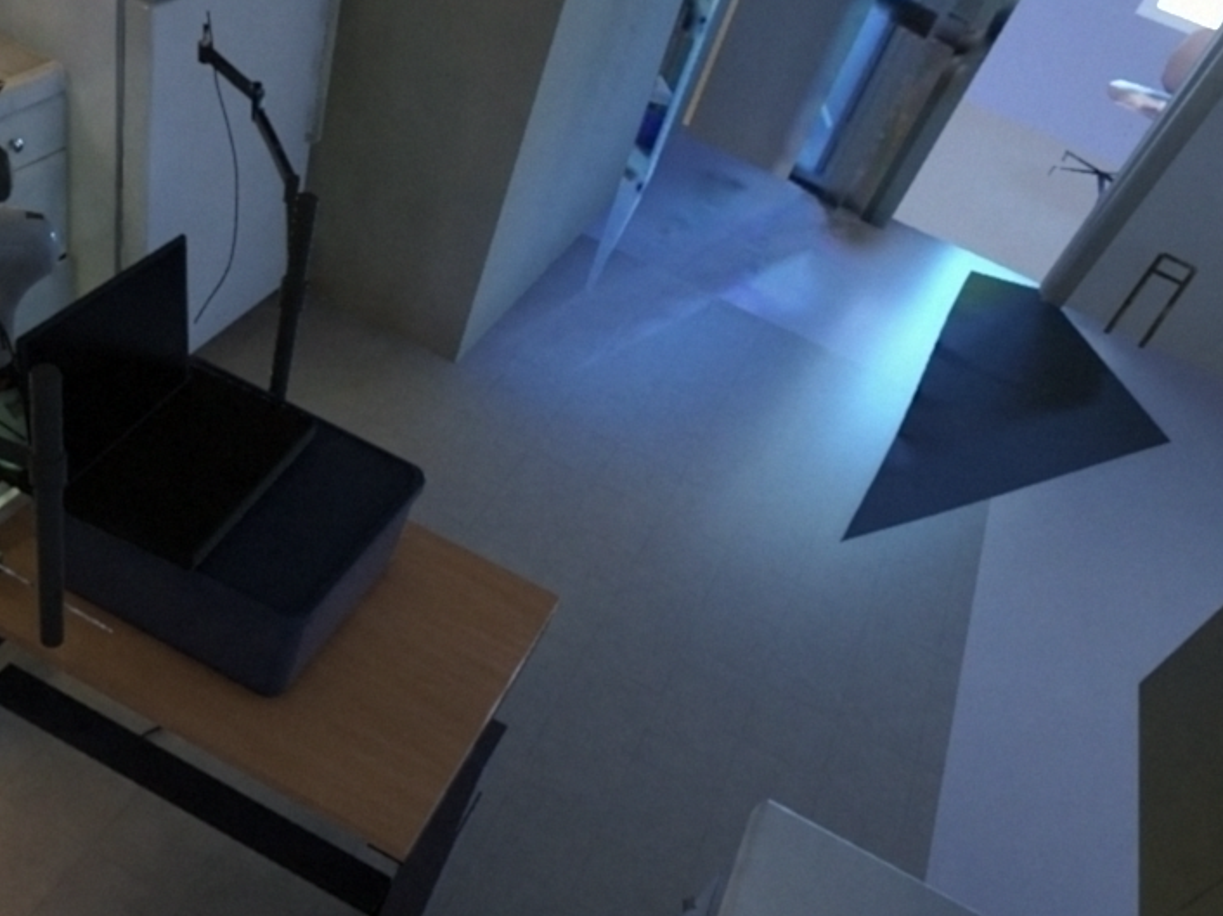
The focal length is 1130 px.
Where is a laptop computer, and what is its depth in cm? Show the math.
Pixel: (125, 428)
Edge pixels: (74, 301), (231, 527)
Apparent size = sqrt((231 - 74)^2 + (527 - 301)^2) = 275 px
Real size ≈ 37.2 cm
Depth = focal length * real size / apparent size = 1130 * 37.2 / 275 = 152.9 cm
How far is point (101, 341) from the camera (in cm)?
153.2
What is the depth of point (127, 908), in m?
2.244
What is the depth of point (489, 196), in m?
3.383
